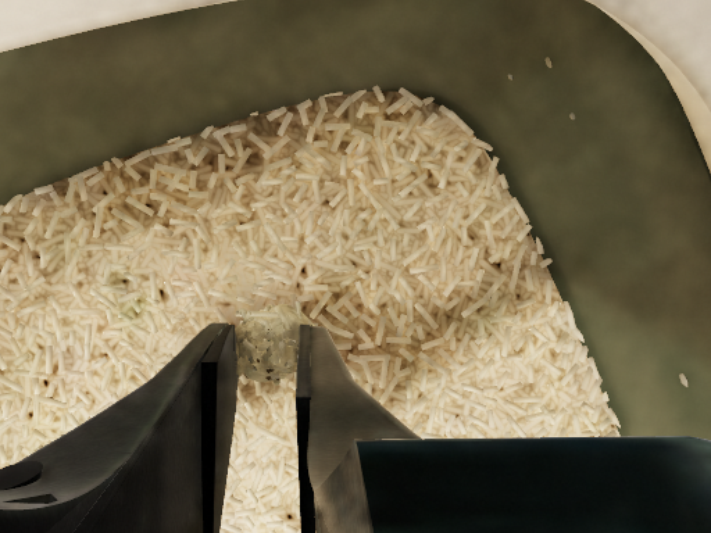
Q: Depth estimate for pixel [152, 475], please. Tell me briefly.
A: The depth is 8.5 cm.
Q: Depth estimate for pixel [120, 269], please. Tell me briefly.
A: The depth is 16.1 cm.
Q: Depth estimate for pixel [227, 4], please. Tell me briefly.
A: The depth is 11.4 cm.
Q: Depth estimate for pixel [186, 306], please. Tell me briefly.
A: The depth is 16.3 cm.
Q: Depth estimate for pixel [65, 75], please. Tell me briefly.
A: The depth is 12.0 cm.
